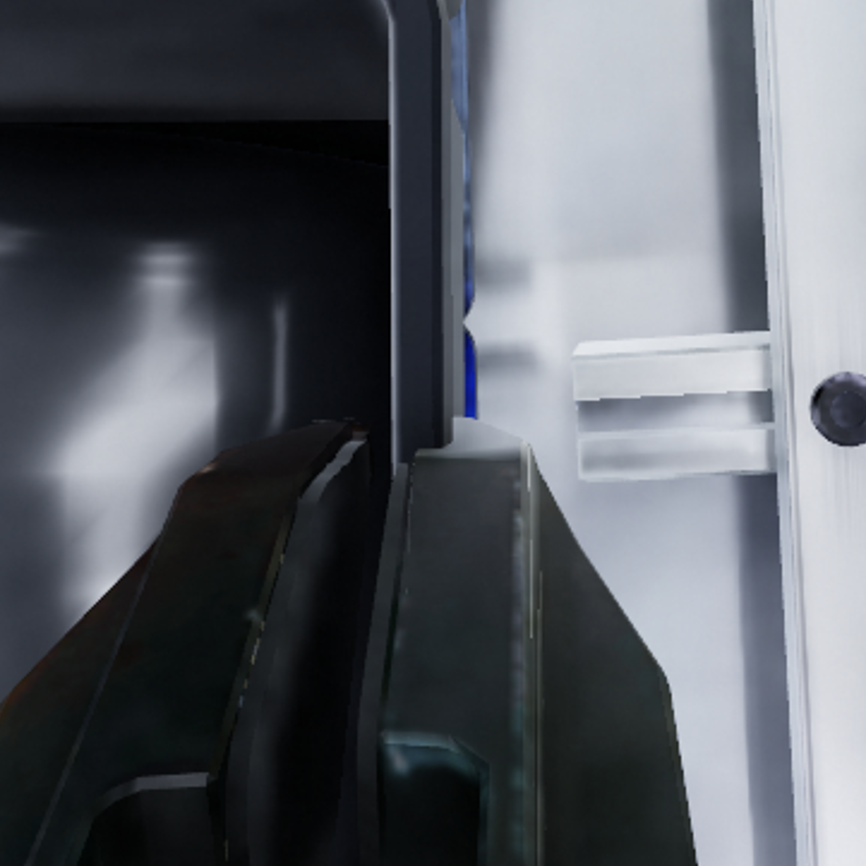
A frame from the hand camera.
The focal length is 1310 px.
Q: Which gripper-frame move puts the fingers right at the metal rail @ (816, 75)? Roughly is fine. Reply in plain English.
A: 6 cm to the right, 0 cm up and 13 cm forward from the fingertips.
